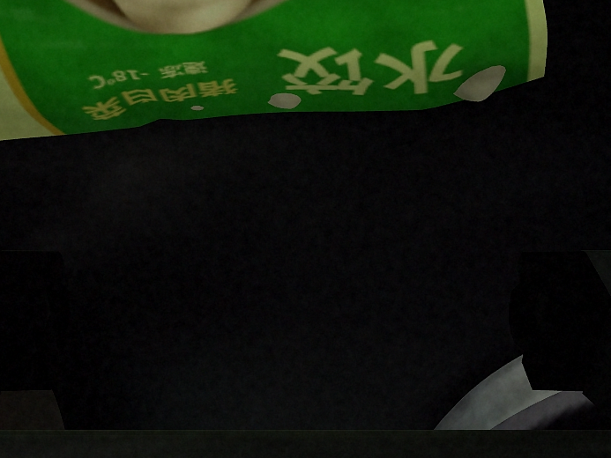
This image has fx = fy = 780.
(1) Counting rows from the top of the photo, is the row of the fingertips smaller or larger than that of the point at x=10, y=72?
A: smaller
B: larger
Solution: B
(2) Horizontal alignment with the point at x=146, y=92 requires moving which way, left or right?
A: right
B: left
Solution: B
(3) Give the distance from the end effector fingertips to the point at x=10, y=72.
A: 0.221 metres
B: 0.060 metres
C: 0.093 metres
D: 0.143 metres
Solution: D
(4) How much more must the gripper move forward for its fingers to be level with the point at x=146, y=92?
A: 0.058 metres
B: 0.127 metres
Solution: B
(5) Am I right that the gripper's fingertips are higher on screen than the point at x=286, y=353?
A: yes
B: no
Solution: A
